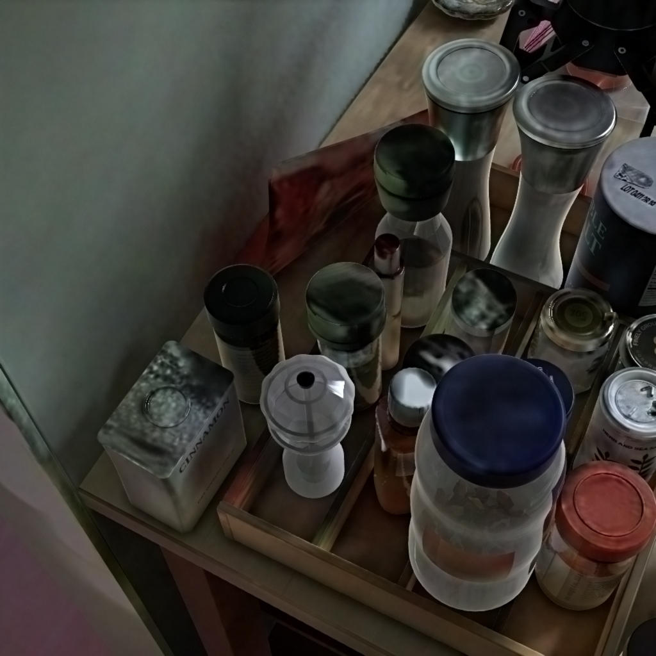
Q: For this image, determine the depth of the surface at (386, 619).
A: 661 mm
Q: how far is it the rectangular tin located at (172, 479) to the surface at (375, 202)
A: 340 mm
Q: How far into the scene is the hourglass-shaped grinder located at (556, 157), counting from the camera?
A: 642 mm
Q: Could you work out the distance between the small jar located at (585, 333) and the surface at (158, 2)?
A: 351 mm
Q: Please estimate how far the surface at (386, 619) lies from the hourglass-shaped grinder located at (556, 157).
A: 323 mm
Q: In terms of distance to the camera, which is greater: the surface at (125, 623) or the rectangular tin located at (172, 479)?
A: the surface at (125, 623)
Q: Tell me the distance from the viewpoint to the surface at (297, 378).
A: 597 mm
Q: How far is the small jar located at (585, 333) from where the picture was taken?
A: 679 mm
